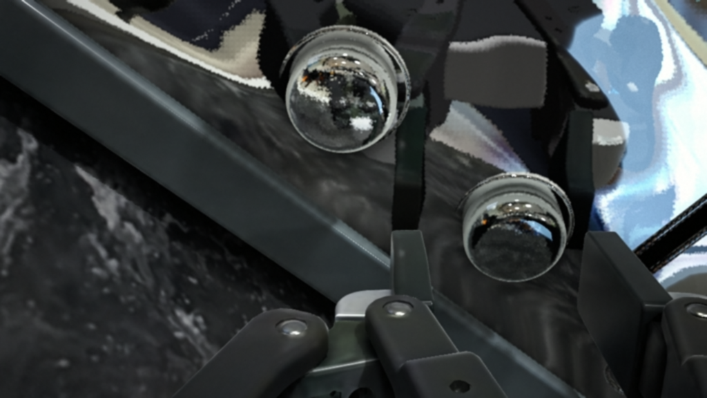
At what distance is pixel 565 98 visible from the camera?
6.36 inches

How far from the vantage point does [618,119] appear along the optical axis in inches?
6.44

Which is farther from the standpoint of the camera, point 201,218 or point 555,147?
point 201,218

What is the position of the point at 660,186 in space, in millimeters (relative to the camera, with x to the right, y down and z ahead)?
(75, -3, 172)

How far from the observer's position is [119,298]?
0.525ft

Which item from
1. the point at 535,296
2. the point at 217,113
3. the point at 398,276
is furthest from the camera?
the point at 535,296

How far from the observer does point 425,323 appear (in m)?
0.120

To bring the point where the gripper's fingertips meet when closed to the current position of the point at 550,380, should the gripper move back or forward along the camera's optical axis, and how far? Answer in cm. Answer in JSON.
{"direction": "forward", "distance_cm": 3.1}

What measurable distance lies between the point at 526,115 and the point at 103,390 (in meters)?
0.110

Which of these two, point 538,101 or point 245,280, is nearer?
point 538,101

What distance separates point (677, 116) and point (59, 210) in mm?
145

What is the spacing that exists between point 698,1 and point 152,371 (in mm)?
141

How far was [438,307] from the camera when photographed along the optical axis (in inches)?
7.51

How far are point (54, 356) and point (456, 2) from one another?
110 millimetres

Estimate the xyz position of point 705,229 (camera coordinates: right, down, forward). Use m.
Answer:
(0.088, 0.008, 0.177)

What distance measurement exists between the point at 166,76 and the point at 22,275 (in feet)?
0.176

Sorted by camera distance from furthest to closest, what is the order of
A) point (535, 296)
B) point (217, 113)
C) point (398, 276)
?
point (535, 296) > point (217, 113) > point (398, 276)

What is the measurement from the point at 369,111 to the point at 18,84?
0.271 ft

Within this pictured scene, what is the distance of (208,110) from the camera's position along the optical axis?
0.167 meters

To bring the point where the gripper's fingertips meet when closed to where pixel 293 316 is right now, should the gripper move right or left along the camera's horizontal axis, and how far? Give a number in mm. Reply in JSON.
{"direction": "left", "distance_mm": 47}

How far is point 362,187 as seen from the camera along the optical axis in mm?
176

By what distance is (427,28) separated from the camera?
15.5cm

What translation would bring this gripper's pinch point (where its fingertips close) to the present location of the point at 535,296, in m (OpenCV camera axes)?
(0.013, 0.010, 0.018)

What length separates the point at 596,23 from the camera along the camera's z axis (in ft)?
0.501

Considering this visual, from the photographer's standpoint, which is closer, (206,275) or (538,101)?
(538,101)

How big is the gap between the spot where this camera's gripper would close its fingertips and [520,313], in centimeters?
2.8

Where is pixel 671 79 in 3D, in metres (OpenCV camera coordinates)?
(0.071, -0.027, 0.158)
